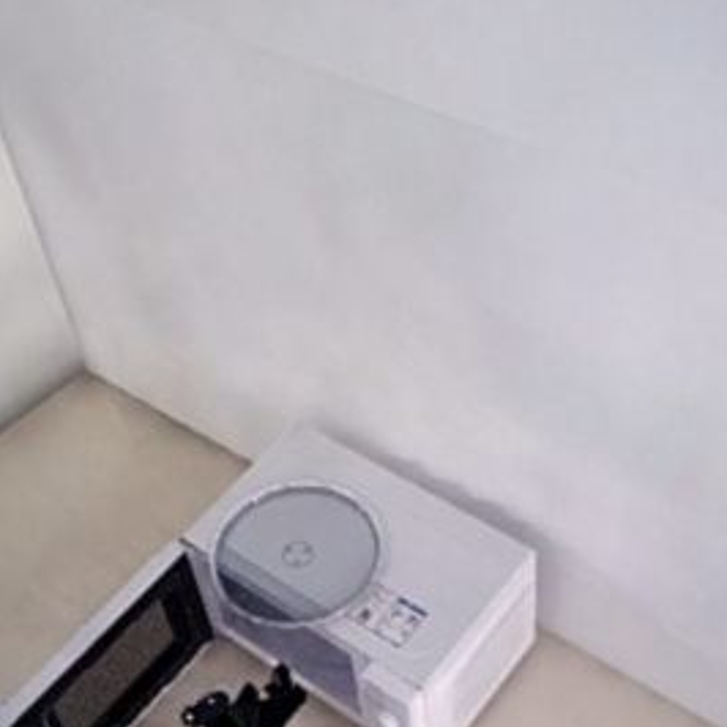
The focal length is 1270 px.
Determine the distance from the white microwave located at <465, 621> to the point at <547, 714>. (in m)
0.3
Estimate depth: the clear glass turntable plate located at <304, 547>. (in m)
1.8
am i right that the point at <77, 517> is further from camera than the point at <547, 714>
Yes
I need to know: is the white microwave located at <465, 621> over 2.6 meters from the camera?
No
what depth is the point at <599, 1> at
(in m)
1.2
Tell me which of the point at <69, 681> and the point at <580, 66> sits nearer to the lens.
point at <580, 66>
